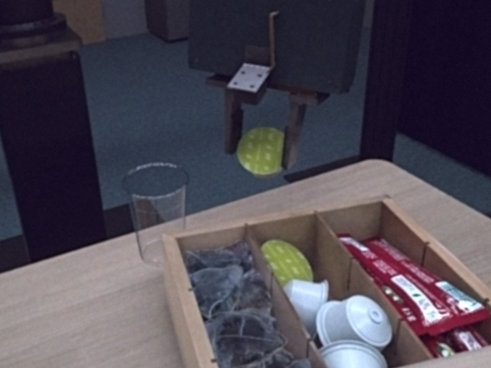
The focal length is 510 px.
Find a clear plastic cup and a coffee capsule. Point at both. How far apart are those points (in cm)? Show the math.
Clear plastic cup: at (163, 213), depth: about 50.8 cm
Coffee capsule: at (263, 159), depth: about 51.2 cm
Offset in the image plane: about 11.3 cm
Depth offset = 51.2 - 50.8 = 0.4 cm
Total distance = sqrt(offset in the image plane^2 + depth offset^2) = sqrt(11.3^2 + 0.4^2) = 11.3 cm
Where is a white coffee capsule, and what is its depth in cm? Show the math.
Location: (332, 327)
Edge pixels: (316, 318), (390, 325)
Size in the image = sqrt((390 - 316)^2 + (325 - 318)^2) = 74 px
Real size: about 5.2 cm
Distance = focal length * real size / size in the image = 510 * 5.2 / 74 = 35.8 cm
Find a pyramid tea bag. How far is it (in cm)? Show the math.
Location: (234, 334)
Edge pixels: (213, 346), (272, 328)
Size in the image = sqrt((272 - 213)^2 + (346 - 328)^2) = 62 px
Real size: about 4.5 cm
Distance = focal length * real size / size in the image = 510 * 4.5 / 62 = 37.0 cm
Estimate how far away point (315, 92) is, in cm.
44.4
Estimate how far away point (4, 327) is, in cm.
48.0
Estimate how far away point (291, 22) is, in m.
0.434
